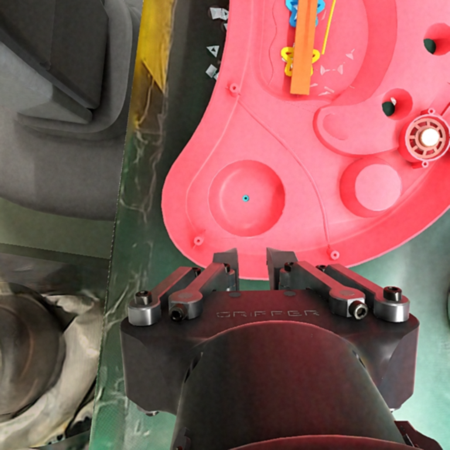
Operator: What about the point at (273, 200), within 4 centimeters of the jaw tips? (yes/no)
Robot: No
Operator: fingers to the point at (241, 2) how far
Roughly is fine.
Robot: 16 centimeters
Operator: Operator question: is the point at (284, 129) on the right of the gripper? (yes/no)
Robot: Yes
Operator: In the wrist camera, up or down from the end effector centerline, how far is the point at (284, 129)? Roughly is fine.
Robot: 8 centimeters up
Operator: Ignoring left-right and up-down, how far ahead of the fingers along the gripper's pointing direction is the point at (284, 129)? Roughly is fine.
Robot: 5 centimeters
